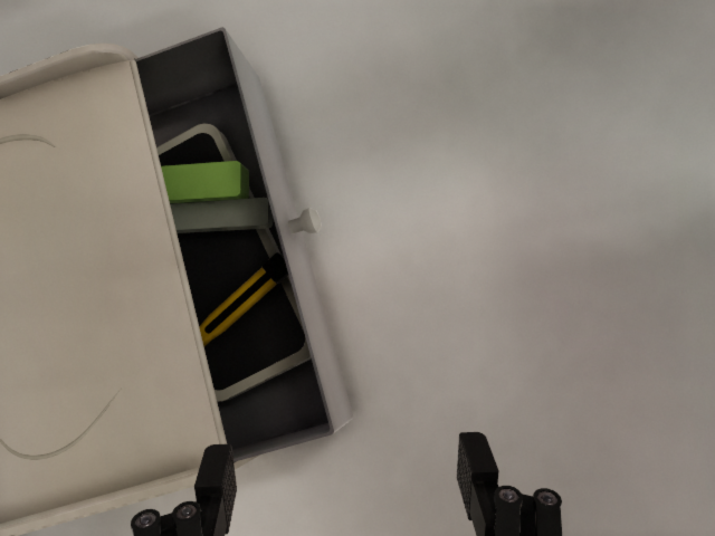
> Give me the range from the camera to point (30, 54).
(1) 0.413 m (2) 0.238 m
(1) 0.413 m
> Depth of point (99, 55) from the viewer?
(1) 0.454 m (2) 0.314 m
(2) 0.314 m
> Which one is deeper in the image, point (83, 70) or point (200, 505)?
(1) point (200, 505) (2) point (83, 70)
(2) point (83, 70)
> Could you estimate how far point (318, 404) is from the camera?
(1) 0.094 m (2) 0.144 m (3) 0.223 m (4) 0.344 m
(4) 0.344 m
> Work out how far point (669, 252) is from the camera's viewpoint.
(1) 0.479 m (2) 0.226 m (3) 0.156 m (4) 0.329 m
(4) 0.329 m
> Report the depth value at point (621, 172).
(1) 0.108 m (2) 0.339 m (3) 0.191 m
(2) 0.339 m
